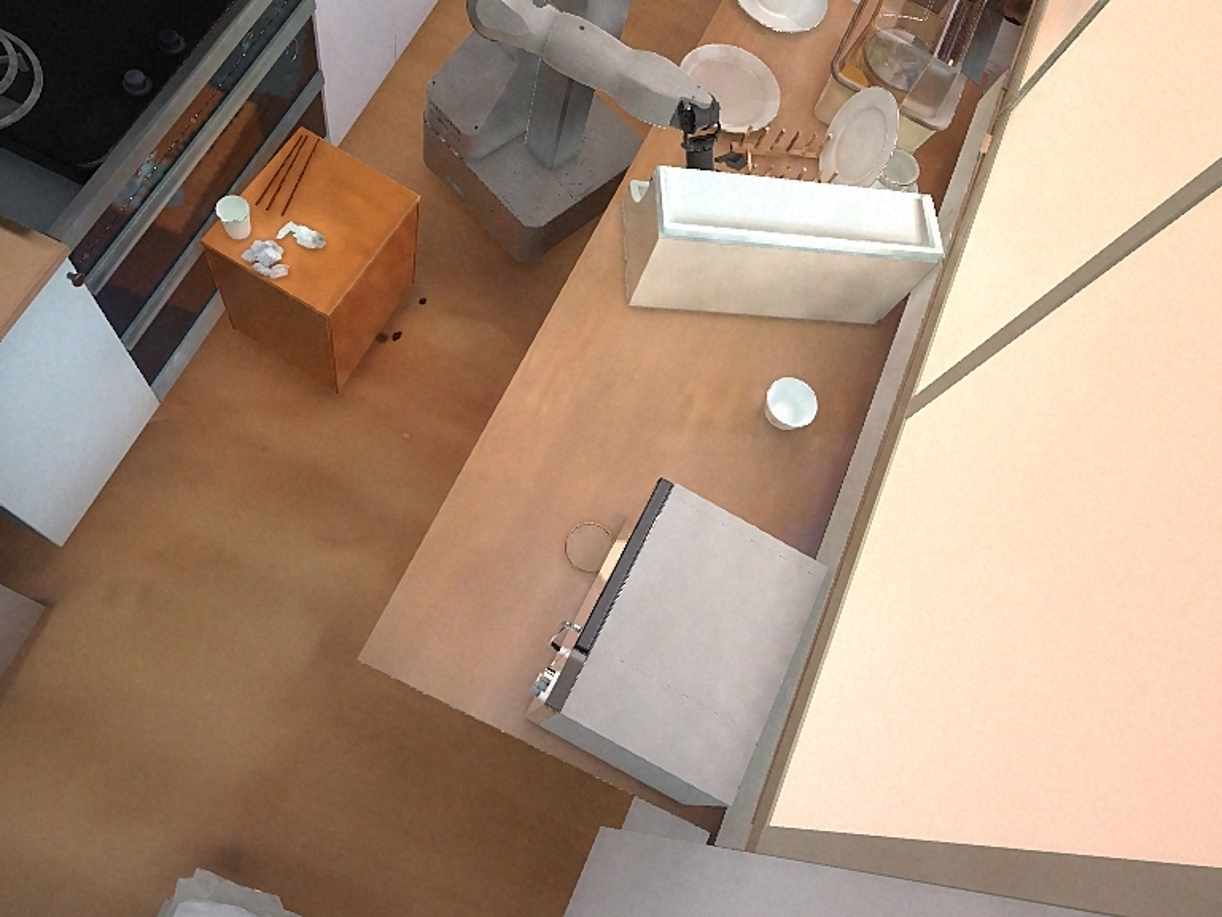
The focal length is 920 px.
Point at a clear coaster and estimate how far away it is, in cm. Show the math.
Location: (578, 548)
Opposite edges: (576, 568), (598, 524)
Size in pixels = √((598 − 576)² + (568 − 524)²) = 49 px
Physical size ≈ 9.5 cm
Distance = focal length × physical size / size in pixels = 920 × 9.5 / 49 = 178.4 cm
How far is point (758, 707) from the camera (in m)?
1.44
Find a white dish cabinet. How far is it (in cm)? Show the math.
Location: (732, 236)
Opposite edges: (624, 234), (936, 258)
Size in pixels = √((936 − 624)² + (258 − 234)²) = 313 px
Physical size ≈ 62.9 cm
Distance = focal length × physical size / size in pixels = 920 × 62.9 / 313 = 184.9 cm
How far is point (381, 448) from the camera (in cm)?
256.9
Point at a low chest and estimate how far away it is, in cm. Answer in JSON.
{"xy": [371, 253], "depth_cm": 222.1}
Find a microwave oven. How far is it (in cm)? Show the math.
Location: (684, 626)
Opposite edges: (614, 767), (747, 524)
Size in pixels = √((747 − 614)² + (767 − 524)²) = 277 px
Physical size ≈ 46.1 cm
Distance = focal length × physical size / size in pixels = 920 × 46.1 / 277 = 153.1 cm
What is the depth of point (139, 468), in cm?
241.5
